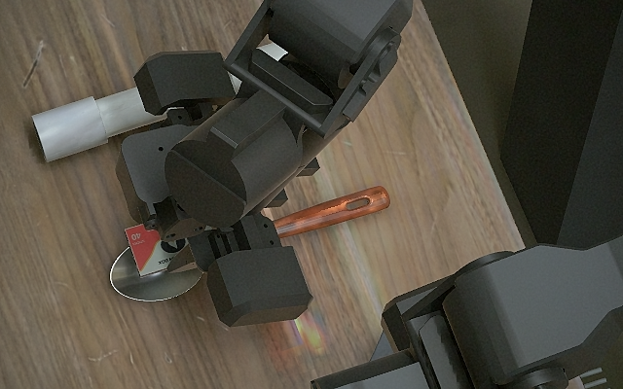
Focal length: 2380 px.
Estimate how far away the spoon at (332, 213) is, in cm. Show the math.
True size ≈ 1.7 cm
Endpoints: (328, 200), (335, 223)
Size in the image = √((335 - 328)² + (223 - 200)²) = 24 px
Distance from the camera = focal length × true size / size in the image = 2380 × 1.7 / 24 = 168.6 cm
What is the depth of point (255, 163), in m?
1.363
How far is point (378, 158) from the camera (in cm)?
164.3
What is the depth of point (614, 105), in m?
2.194
